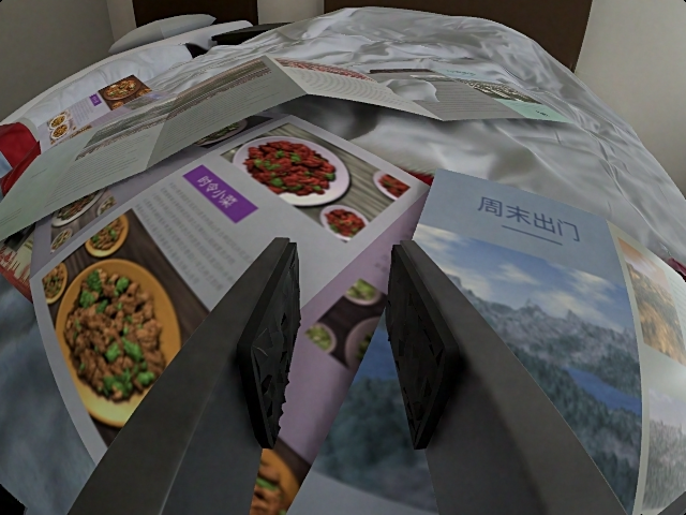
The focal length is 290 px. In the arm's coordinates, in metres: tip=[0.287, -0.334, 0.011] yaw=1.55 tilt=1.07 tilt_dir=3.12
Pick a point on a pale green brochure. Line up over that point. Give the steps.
Pale green brochure: at (193, 119)
Spot straight below the gripper: (341, 340)
Gap right in the picture ≈ -0.124 m
Gap up in the picture ≈ 0.172 m
Picture right, in the arm's axes = (cos(yaw), sin(yaw)) = (cos(1.55), sin(1.55)) = (0.021, 1.000)
Picture up, in the arm's axes = (-sin(yaw), cos(yaw)) = (-1.000, 0.021)
Move = gap right × picture right + gap up × picture up = -0.124 × (0.021, 1.000) + 0.172 × (-1.000, 0.021) = (-0.175, -0.120) m
Goal = tip + move = (0.287, -0.334) + (-0.175, -0.120) = (0.112, -0.454) m
Distance to move = √((-0.175)² + (-0.120)²) = 0.212 m
Lined up to begin with (within 0.02 m)? 0.212 ≥ 0.02, so no
